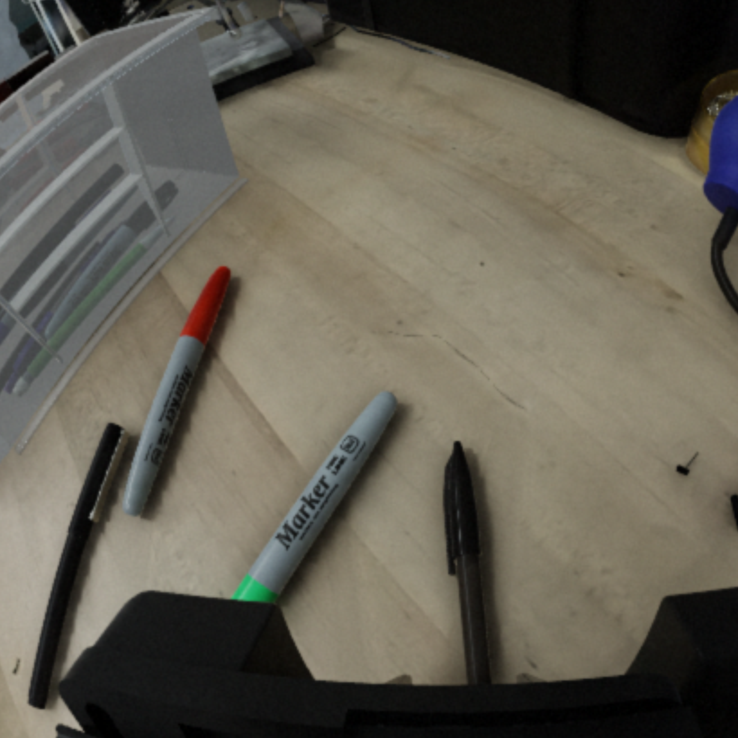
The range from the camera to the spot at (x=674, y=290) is 21.4 cm.
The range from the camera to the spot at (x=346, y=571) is 17.3 cm.
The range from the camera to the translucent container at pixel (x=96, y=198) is 24.1 cm.
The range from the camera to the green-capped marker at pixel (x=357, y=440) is 18.8 cm.
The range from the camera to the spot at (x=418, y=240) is 26.0 cm.
